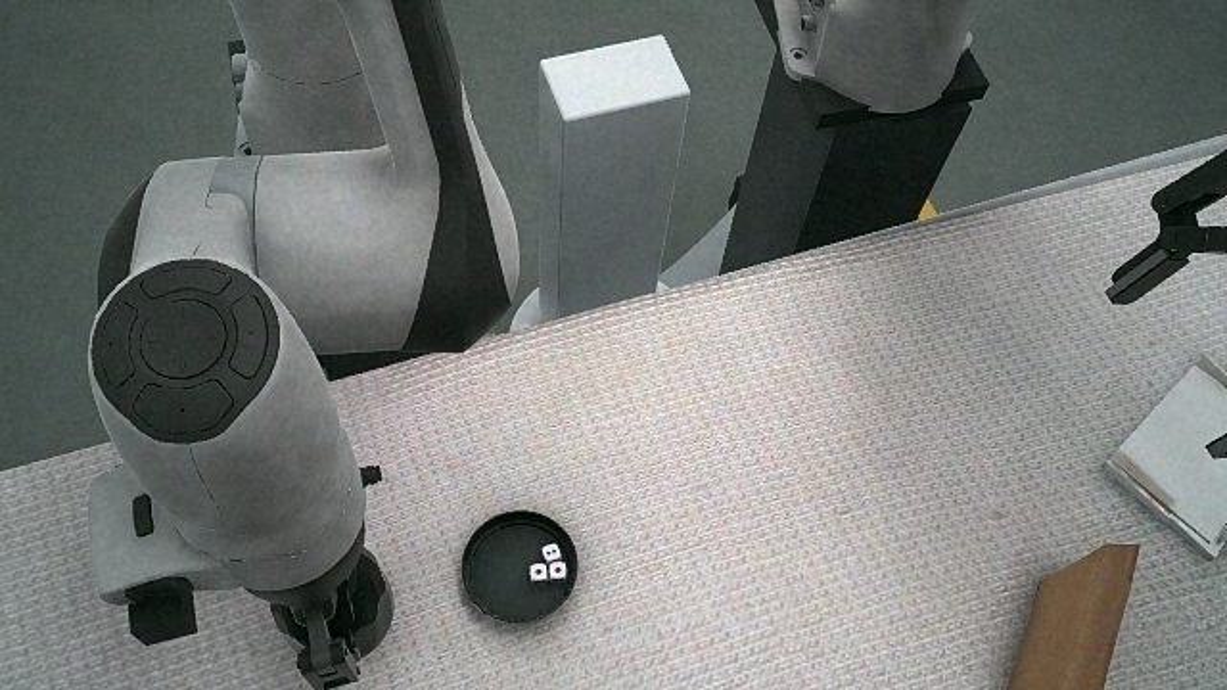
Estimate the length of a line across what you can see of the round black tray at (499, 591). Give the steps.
Actual size ≈ 8.5 cm
Edges: (520, 509), (520, 626)
Apparent size = 626 − 509 = 117 px
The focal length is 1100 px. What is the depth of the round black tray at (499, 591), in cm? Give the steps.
Distance = focal length × actual size / apparent size = 1100 × 8.5 / 117 = 79.9 cm
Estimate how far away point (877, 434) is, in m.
0.857
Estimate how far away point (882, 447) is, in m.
0.851
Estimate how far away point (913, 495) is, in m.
0.833
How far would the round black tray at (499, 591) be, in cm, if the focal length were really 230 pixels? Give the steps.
Distance = focal length × actual size / apparent size = 230 × 8.5 / 117 = 16.7 cm
